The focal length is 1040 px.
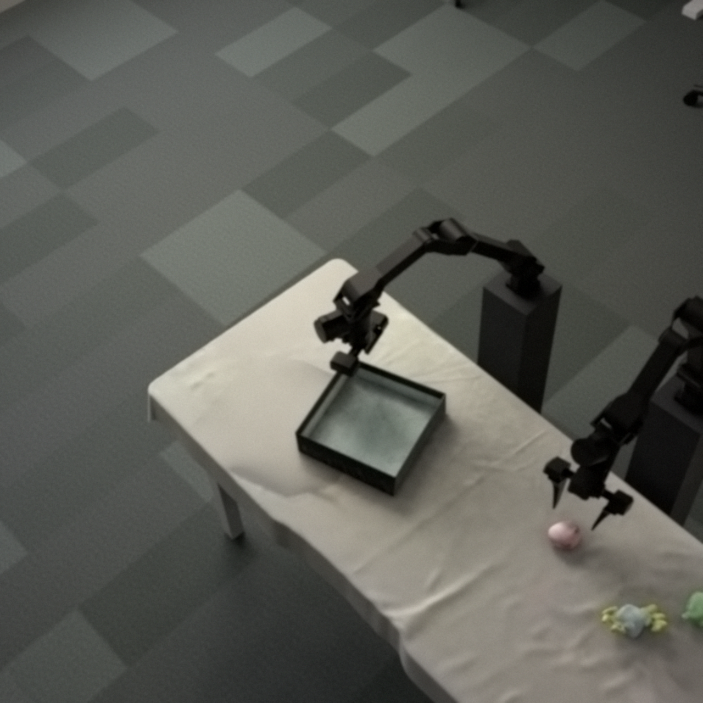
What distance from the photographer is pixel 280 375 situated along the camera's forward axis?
253.8 cm

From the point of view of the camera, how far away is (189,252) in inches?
150.83

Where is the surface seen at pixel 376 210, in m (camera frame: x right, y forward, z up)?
(0.094, 3.924, 0.532)

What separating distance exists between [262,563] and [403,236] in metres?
1.385

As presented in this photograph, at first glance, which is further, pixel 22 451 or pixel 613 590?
pixel 22 451

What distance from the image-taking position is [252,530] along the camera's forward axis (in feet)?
10.176

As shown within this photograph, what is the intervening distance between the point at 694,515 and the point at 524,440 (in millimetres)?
953

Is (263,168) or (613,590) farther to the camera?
(263,168)

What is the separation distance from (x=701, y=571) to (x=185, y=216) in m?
2.442

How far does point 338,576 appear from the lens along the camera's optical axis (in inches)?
87.93

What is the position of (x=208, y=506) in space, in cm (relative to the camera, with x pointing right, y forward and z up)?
(-43.2, 316.1, -46.9)

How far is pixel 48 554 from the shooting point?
3084 millimetres

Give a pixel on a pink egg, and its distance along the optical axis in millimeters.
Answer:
[568, 531], 2181 millimeters

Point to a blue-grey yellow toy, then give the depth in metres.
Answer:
[632,620], 2.050 metres

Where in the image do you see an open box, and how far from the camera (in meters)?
(385, 429), 2.422 meters

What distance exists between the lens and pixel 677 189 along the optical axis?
3.918 meters

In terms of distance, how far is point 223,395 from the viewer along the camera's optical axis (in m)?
2.508

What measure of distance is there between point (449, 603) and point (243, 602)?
0.979 metres

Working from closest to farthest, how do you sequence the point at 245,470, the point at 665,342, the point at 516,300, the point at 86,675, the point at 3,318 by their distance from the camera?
the point at 665,342, the point at 245,470, the point at 516,300, the point at 86,675, the point at 3,318

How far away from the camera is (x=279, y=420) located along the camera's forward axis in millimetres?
2456
